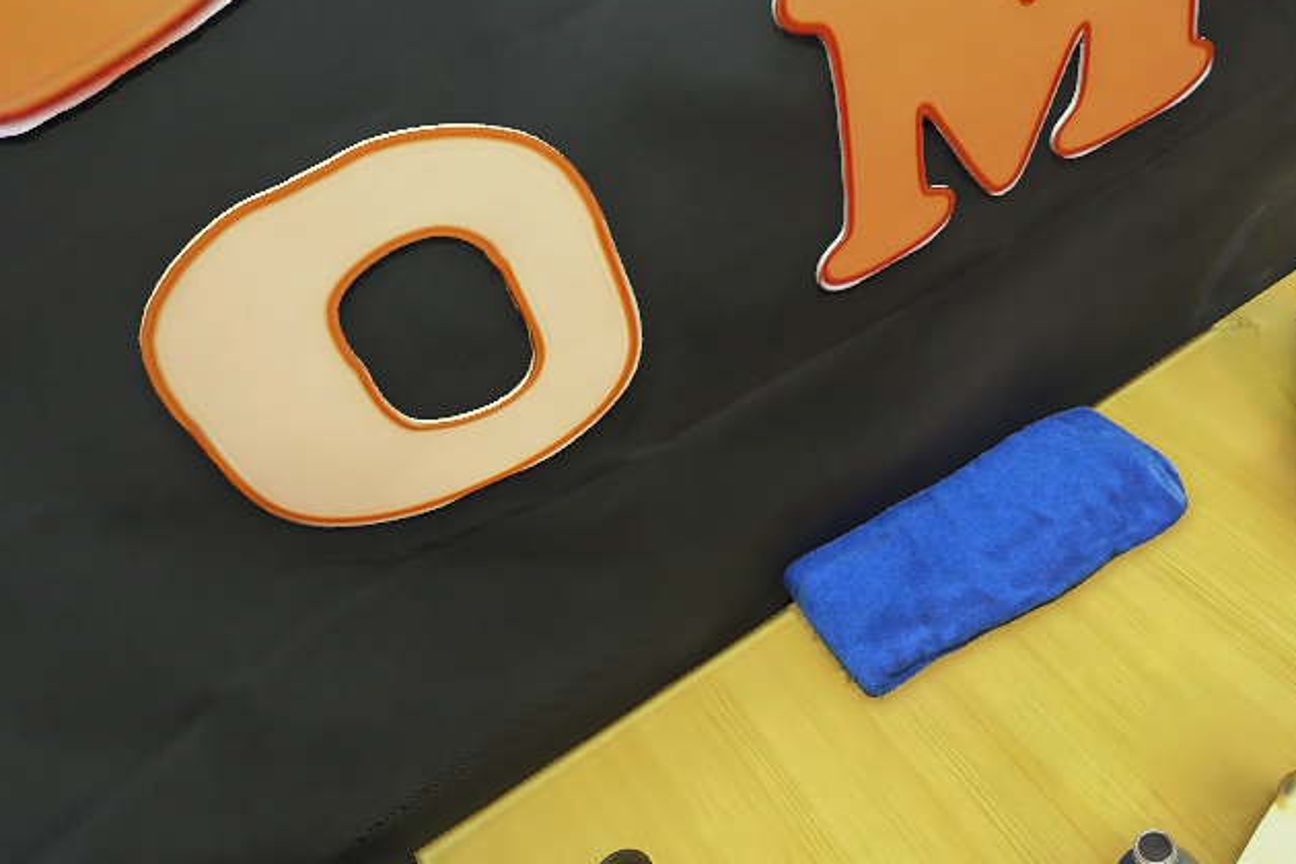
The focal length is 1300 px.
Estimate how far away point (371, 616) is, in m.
1.01
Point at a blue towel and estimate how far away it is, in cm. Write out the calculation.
Pixel: (998, 558)
Edge pixels: (821, 640), (1152, 448)
Size in the image = sqrt((1152 - 821)**2 + (640 - 448)**2) = 383 px
Real size ~ 37.7 cm
Distance from the camera = focal length * real size / size in the image = 1300 * 37.7 / 383 = 128.0 cm
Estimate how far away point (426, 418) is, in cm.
88.9
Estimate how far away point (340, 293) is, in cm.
78.3
